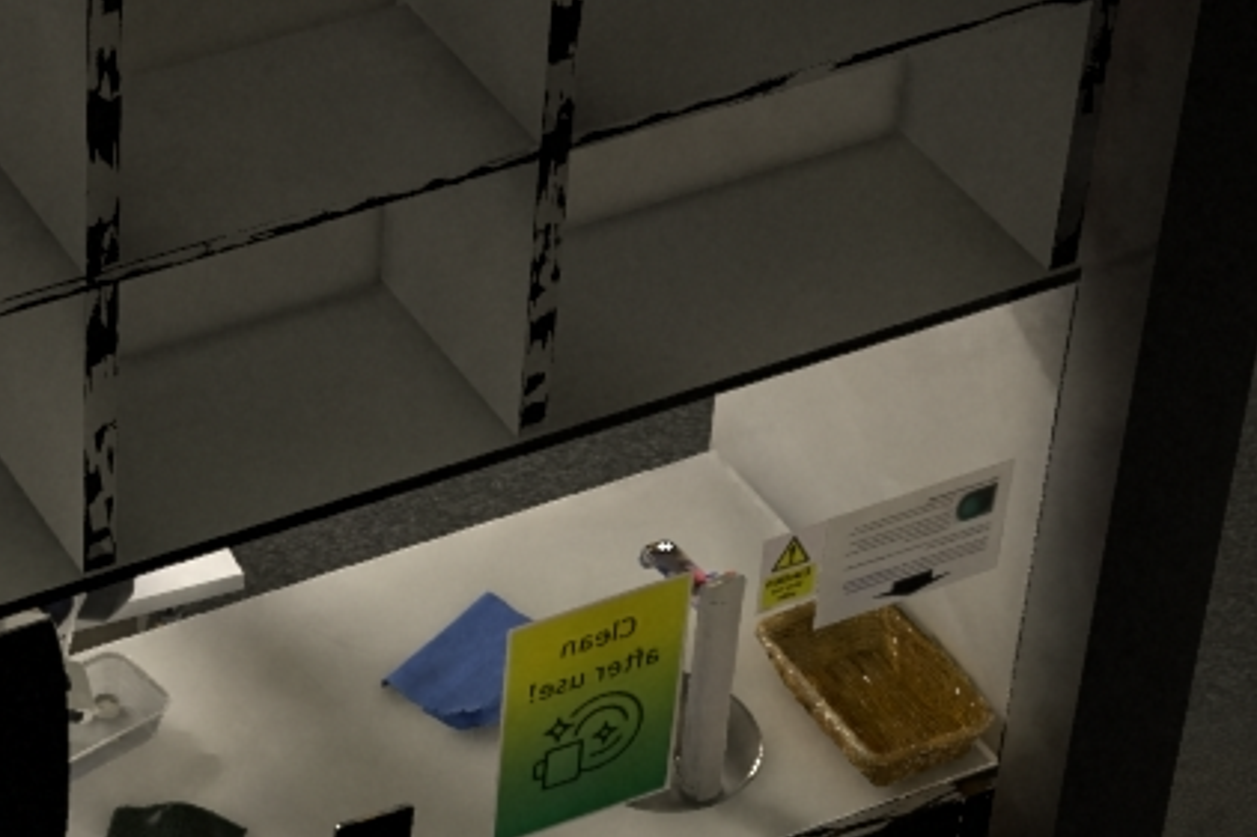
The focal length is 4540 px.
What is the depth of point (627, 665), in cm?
449.0
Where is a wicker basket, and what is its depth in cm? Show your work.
Pixel: (892, 731)
Endpoints: (804, 604), (946, 762)
Size in the image = sqrt((946 - 804)**2 + (762 - 604)**2) = 212 px
Physical size ~ 23.9 cm
Distance = focal length * physical size / size in the image = 4540 * 23.9 / 212 = 511.8 cm
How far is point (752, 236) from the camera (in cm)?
450.7
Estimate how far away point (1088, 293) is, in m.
4.47
